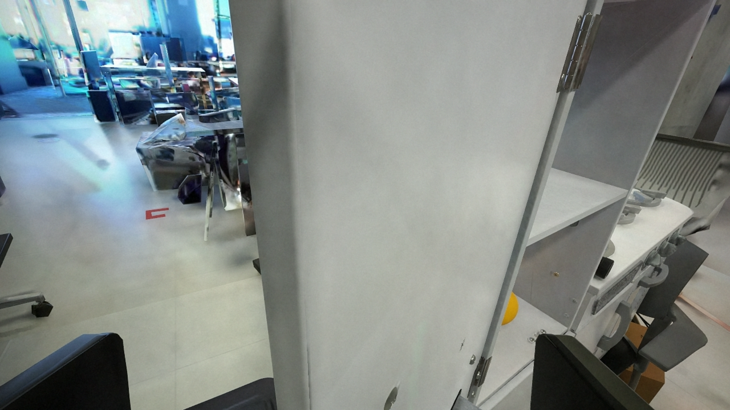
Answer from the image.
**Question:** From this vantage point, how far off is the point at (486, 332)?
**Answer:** roughly 0.314 m

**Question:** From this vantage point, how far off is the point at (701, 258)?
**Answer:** roughly 0.776 m

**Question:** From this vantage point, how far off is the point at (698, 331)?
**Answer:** roughly 0.732 m

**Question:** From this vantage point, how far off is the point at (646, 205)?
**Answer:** roughly 0.754 m

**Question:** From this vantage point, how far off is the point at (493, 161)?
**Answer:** roughly 0.117 m

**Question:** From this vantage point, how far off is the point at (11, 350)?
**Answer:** roughly 1.304 m

